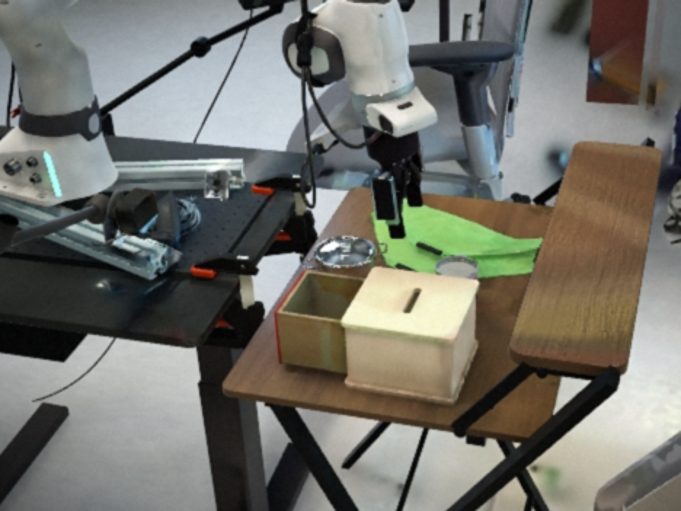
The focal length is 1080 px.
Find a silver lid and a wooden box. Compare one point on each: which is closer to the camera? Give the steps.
Silver lid: at (361, 252), depth ≈ 171.4 cm
Wooden box: at (379, 342), depth ≈ 141.9 cm
Depths: 141.9 < 171.4
Closer to the camera: wooden box
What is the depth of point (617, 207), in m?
1.615
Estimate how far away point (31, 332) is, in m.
1.739
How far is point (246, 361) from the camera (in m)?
1.529
